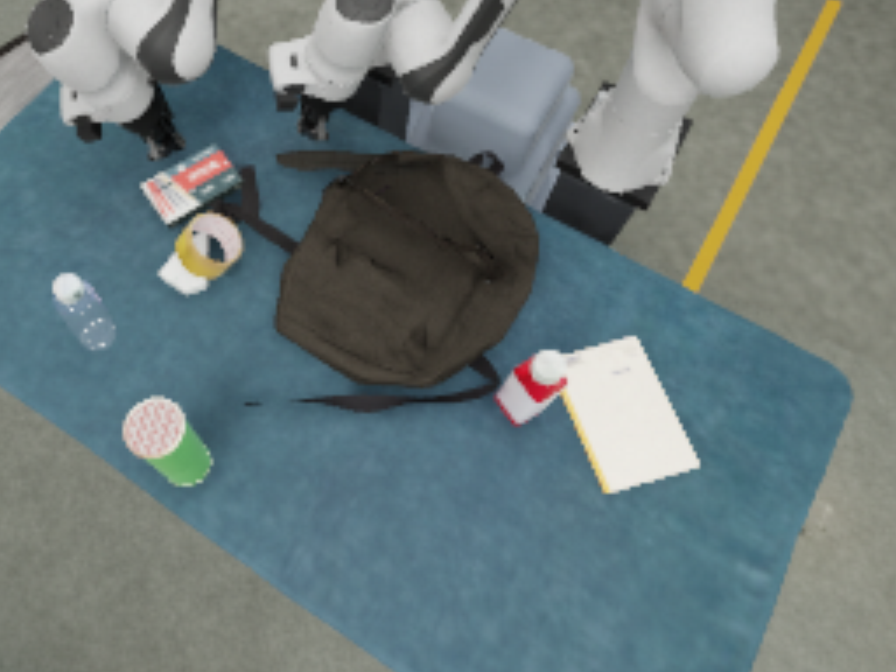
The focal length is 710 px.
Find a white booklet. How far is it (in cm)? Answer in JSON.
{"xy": [635, 397], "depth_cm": 104.8}
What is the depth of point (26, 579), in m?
1.657
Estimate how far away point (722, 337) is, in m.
1.094
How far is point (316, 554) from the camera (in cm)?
95.7
